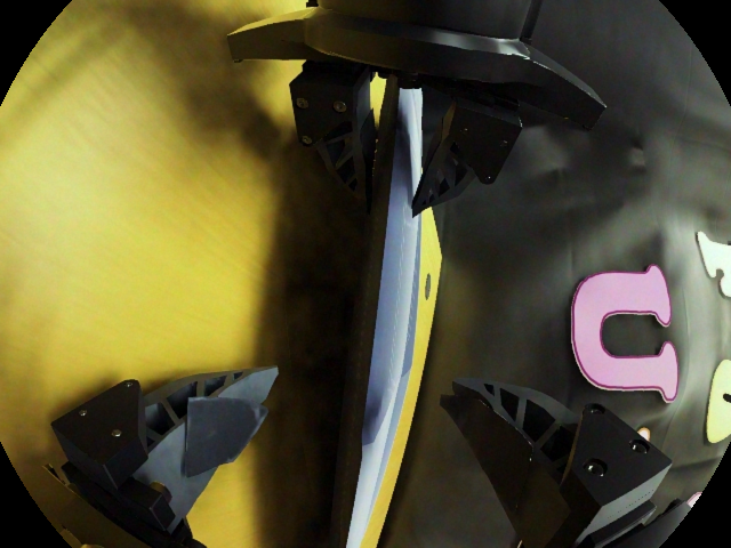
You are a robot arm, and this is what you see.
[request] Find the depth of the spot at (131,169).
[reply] About 6.7 centimeters
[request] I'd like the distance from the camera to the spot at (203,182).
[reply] About 9.8 centimeters
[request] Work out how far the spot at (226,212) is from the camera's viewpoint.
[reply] About 11.3 centimeters
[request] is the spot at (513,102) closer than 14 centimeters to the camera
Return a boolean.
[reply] True
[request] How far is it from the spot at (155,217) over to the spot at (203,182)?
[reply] About 2.7 centimeters
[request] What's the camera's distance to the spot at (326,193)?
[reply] About 18.9 centimeters
